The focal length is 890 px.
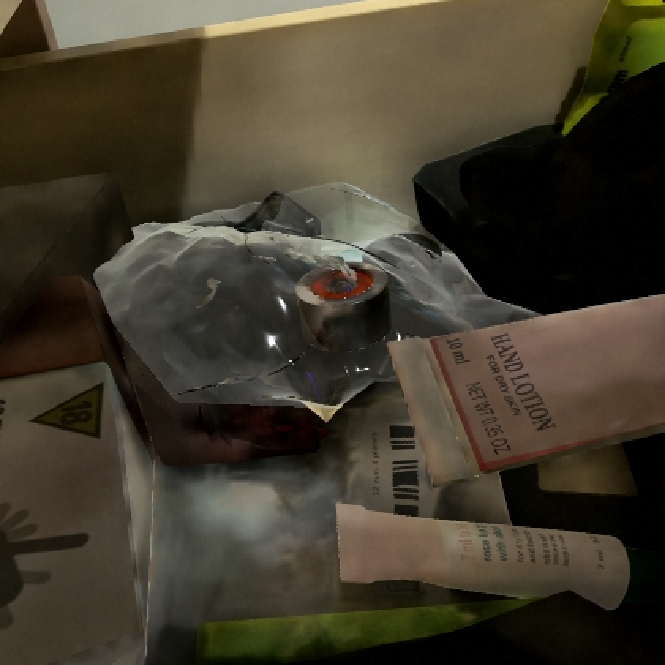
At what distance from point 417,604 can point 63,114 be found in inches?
7.83

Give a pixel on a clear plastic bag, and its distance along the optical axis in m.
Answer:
(250, 371), 0.217 m

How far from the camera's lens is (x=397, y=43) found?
0.960 feet

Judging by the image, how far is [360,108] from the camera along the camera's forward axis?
0.303m

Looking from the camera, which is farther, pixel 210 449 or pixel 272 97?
pixel 272 97

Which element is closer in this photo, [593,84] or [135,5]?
[593,84]

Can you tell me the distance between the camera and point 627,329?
0.131 meters

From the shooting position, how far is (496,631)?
163mm

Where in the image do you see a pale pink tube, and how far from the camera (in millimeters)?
(539, 371), 129 millimeters

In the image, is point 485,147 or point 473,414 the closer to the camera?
point 473,414

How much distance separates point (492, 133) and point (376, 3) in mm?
59

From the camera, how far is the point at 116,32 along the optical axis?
43.54 inches

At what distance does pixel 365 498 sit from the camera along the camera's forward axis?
0.689 ft

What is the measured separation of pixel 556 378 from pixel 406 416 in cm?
10.8

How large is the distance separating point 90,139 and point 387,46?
102 mm

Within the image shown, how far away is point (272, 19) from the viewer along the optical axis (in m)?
0.291

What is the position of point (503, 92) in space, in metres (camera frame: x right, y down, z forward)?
(0.057, -0.080, 0.305)

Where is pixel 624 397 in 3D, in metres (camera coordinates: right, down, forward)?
(0.040, 0.009, 0.123)

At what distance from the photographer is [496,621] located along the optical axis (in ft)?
0.543
